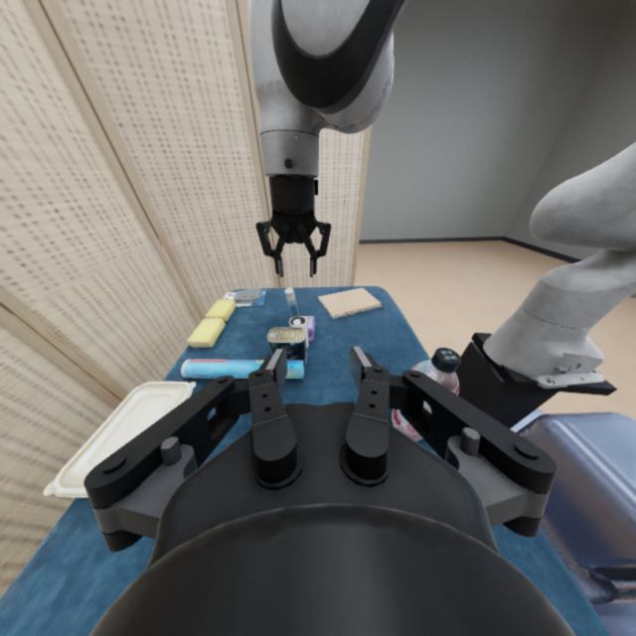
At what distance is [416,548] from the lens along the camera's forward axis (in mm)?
21

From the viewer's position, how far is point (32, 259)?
495 millimetres

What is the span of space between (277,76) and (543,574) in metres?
0.691

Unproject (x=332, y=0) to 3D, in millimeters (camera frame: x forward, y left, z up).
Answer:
(131, -10, 221)

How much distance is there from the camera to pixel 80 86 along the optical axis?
57.1cm

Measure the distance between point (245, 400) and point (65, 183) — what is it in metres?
0.940

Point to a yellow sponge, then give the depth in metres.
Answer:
[226, 307], 0.680 metres

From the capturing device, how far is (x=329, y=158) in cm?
89.0

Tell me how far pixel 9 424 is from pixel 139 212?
2.475ft

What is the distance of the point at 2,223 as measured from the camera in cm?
45.0

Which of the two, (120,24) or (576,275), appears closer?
(576,275)

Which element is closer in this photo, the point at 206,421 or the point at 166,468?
the point at 166,468

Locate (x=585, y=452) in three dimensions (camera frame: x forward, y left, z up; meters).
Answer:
(0.325, -0.463, -0.233)

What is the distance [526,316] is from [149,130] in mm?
1283

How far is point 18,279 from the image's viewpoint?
1.556 feet

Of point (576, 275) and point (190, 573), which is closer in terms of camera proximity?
point (190, 573)

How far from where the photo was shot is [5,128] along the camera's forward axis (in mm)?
449

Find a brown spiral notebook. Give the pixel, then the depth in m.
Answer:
(366, 301), 0.741 m

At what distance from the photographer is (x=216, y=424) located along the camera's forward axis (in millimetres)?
97
